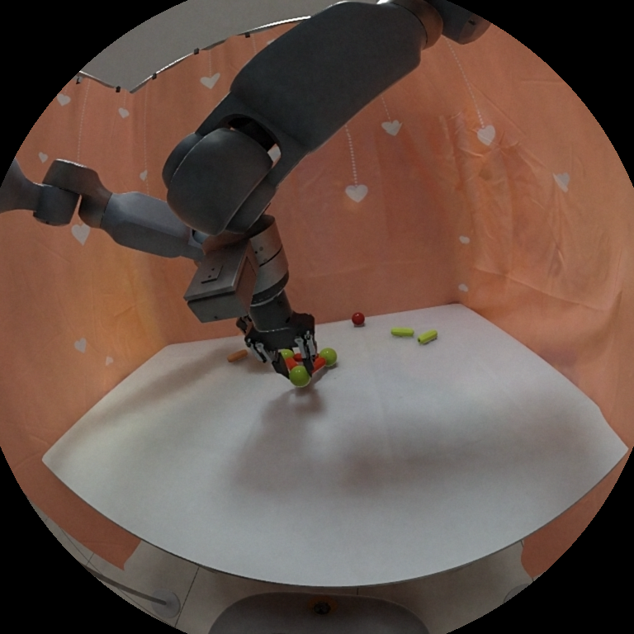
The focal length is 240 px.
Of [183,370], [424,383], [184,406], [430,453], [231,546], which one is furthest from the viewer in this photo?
[183,370]

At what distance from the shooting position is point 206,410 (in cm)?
35.2

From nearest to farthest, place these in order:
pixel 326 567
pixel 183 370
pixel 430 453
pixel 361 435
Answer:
pixel 326 567 → pixel 430 453 → pixel 361 435 → pixel 183 370

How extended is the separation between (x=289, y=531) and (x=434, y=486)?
0.473 ft

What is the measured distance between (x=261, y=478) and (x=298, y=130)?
334 mm

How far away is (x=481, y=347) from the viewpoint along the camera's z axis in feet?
1.225

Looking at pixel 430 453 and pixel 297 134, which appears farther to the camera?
pixel 430 453

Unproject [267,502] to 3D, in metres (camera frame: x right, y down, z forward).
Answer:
(-0.050, 0.190, 0.186)

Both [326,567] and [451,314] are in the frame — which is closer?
[326,567]

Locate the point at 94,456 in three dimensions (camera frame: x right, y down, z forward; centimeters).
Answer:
(-38.3, 24.1, 22.2)

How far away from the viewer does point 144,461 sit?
0.766ft

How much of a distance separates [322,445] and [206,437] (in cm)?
17.3

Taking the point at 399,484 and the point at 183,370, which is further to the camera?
the point at 183,370

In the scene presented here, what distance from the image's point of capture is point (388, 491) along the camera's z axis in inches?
7.02

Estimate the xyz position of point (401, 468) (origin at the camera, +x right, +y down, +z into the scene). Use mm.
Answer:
(89, 159, 201)

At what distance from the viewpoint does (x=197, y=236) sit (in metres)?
0.425

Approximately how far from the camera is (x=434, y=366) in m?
0.361

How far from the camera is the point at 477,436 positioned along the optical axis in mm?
205

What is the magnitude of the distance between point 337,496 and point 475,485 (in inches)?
5.45

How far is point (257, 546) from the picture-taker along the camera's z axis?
136 millimetres

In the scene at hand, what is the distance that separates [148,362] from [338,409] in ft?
2.036

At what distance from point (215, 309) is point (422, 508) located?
0.804ft

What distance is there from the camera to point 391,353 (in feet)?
1.420
